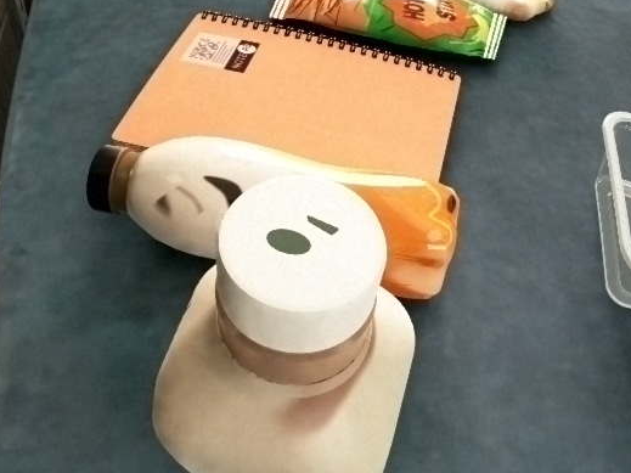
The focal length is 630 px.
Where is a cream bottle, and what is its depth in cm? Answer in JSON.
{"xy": [338, 403], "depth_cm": 13.5}
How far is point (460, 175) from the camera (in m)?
0.414
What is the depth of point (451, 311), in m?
0.362
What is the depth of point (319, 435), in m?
0.135
